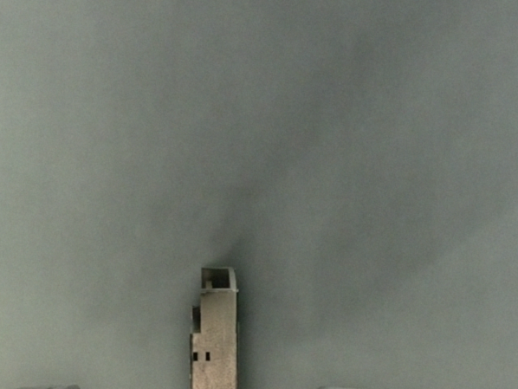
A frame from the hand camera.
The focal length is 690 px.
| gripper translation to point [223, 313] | Right by 4 mm, up by 1 mm and forward by 14 mm. |
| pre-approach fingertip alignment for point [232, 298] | Right by 6 mm and up by 3 mm. |
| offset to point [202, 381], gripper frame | Right by 1 mm, down by 11 mm and forward by 10 mm. |
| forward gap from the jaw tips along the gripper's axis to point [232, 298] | 15 mm. |
